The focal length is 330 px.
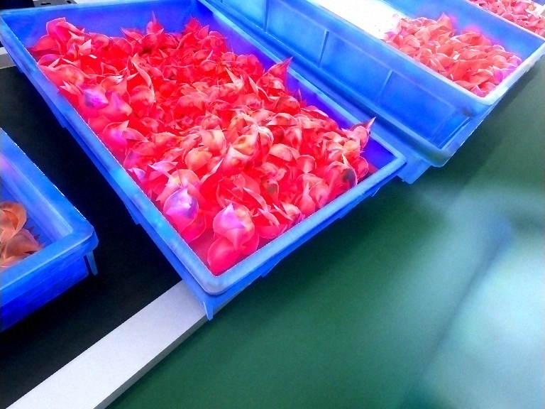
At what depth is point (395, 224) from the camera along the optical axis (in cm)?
44.4

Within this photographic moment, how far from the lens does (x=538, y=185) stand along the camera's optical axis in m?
0.577

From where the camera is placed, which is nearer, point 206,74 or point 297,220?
point 297,220

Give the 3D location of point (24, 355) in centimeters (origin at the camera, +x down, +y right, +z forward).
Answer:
(11.3, -18.5, 24.5)

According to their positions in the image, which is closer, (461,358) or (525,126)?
(461,358)

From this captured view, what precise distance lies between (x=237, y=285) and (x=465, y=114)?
313 millimetres

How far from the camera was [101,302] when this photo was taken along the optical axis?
0.918ft

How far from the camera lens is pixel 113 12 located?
17.84 inches

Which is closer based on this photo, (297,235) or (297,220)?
(297,235)

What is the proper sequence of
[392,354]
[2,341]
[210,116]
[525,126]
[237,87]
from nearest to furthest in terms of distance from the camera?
[2,341], [392,354], [210,116], [237,87], [525,126]

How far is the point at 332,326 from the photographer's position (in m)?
0.336

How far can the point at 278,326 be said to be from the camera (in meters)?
0.324

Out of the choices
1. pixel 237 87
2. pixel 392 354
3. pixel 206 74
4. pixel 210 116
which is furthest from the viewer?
pixel 206 74

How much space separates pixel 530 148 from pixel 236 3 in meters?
0.620

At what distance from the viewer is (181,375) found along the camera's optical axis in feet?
0.920

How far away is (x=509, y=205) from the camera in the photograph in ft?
1.719

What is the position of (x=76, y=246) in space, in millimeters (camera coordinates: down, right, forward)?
(30, -139, 233)

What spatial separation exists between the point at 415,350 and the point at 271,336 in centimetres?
15.3

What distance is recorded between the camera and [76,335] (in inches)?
10.27

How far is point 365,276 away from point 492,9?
0.904 meters

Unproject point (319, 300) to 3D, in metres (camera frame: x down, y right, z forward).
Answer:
(0.103, 0.050, 0.351)

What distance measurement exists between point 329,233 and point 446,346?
17.3 centimetres

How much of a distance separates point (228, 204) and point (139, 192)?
7.3cm
